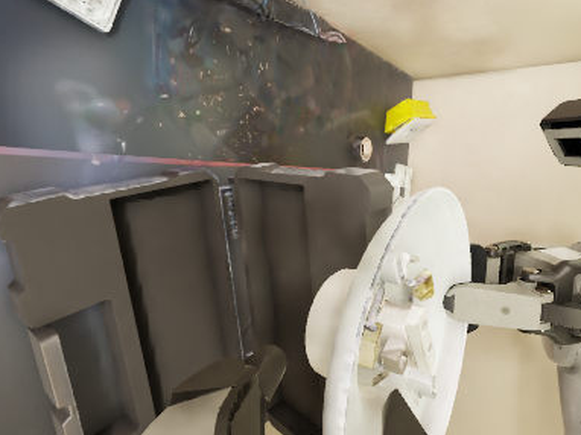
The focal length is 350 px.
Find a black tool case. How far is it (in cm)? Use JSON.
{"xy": [171, 242], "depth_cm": 35.2}
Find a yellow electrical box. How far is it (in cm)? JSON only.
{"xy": [415, 122], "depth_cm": 68.9}
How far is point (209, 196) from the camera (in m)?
0.364
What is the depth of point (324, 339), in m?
0.151
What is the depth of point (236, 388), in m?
0.082
